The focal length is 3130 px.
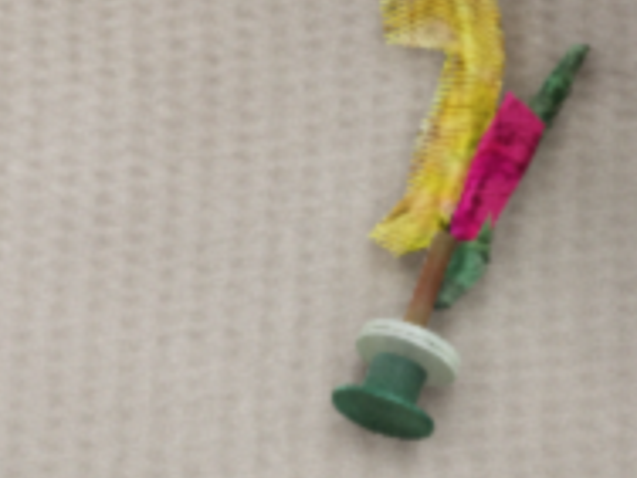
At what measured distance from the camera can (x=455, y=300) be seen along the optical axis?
1015mm

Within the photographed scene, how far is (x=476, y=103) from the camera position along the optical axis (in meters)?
1.048

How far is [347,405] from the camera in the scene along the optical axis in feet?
3.268

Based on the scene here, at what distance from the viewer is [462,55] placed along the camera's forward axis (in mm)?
1059

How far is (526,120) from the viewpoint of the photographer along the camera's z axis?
1040 millimetres

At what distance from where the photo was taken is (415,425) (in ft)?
3.253

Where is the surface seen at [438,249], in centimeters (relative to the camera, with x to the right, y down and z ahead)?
(3.9, 0.3, 101.7)

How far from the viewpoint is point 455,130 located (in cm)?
104.4

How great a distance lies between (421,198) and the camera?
1031 mm

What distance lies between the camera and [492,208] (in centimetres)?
102.8

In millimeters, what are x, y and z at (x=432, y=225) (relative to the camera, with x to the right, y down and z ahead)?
(37, -4, 1024)
